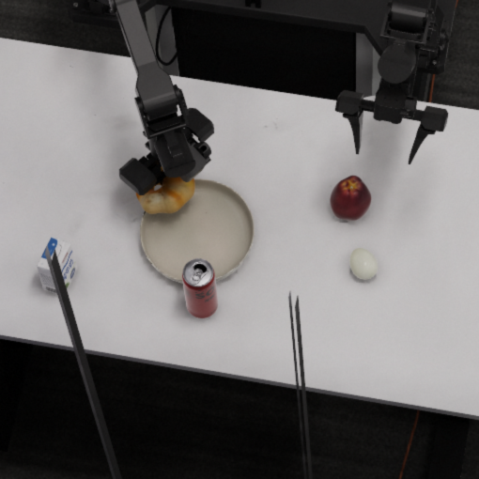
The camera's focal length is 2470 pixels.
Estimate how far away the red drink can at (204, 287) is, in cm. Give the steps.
Real span ≈ 5.8 cm
Edge pixels: (184, 290), (216, 286)
Span in pixels = √((216 − 184)² + (290 − 286)²) = 32 px
Distance from the camera = focal length × real span / span in pixels = 2470 × 5.8 / 32 = 447.7 cm
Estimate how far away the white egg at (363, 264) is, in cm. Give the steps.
Real span ≈ 5.6 cm
Edge pixels: (363, 247), (363, 278)
Span in pixels = 278 − 247 = 31 px
Distance from the camera = focal length × real span / span in pixels = 2470 × 5.6 / 31 = 446.2 cm
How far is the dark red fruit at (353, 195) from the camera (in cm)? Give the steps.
Real span ≈ 8.3 cm
Edge pixels: (334, 215), (365, 184)
Span in pixels = √((365 − 334)² + (215 − 184)²) = 44 px
Distance from the camera = focal length × real span / span in pixels = 2470 × 8.3 / 44 = 465.9 cm
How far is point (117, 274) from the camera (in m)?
4.49
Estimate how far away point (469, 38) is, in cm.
548.3
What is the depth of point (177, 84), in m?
4.64
